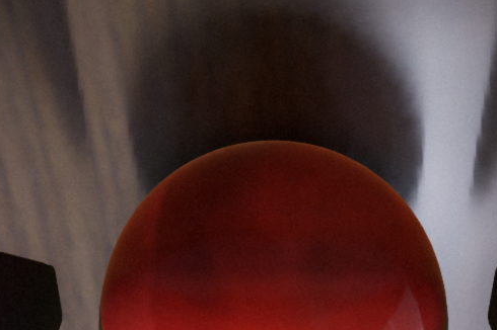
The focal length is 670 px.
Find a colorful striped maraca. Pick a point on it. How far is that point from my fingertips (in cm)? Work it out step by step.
Where the fingertips would meet: at (275, 290), depth ≈ 11.3 cm
Colorful striped maraca: at (279, 298), depth ≈ 8.4 cm
Ahead = object depth - fingertip depth = 8.4 - 11.3 = -2.9 cm
Right of the fingertips ≈ 0.0 cm
Down from the fingertips ≈ -0.7 cm
Total distance = sqrt(ahead^2 + right^2 + down^2) = sqrt((-2.9)^2 + 0.0^2 + (-0.7)^2) = 3.0 cm
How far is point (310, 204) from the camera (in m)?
0.092
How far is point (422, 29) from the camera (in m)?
0.115
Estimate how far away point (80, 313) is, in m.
0.155
